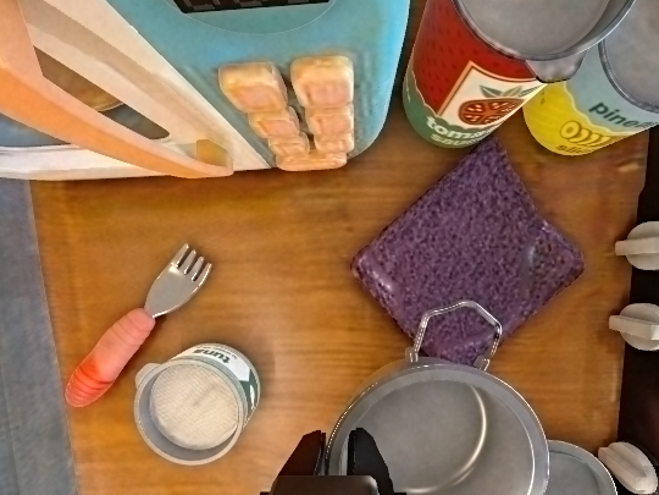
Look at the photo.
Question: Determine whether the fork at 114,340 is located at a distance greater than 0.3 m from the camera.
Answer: no

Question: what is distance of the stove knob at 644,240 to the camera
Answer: Roughly 0.147 m from the viewpoint.

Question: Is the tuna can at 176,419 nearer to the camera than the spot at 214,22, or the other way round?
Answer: That would be the spot at 214,22.

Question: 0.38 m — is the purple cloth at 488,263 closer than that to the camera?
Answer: yes

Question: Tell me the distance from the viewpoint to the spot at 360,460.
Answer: Roughly 0.104 m from the viewpoint.

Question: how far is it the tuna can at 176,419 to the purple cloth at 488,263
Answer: approx 0.216 m

